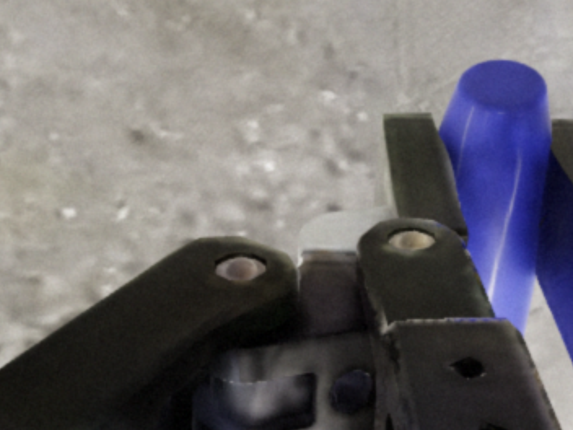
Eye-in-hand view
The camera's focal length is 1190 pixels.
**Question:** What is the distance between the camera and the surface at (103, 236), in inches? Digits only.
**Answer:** 10.8

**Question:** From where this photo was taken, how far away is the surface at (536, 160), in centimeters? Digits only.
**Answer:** 15.5

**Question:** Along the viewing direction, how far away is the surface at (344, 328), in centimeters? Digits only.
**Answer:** 12.3

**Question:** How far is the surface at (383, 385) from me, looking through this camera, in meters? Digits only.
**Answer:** 0.107

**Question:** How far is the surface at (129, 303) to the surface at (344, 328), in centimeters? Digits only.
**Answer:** 2.3

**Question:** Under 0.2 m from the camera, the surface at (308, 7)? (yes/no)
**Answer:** No.

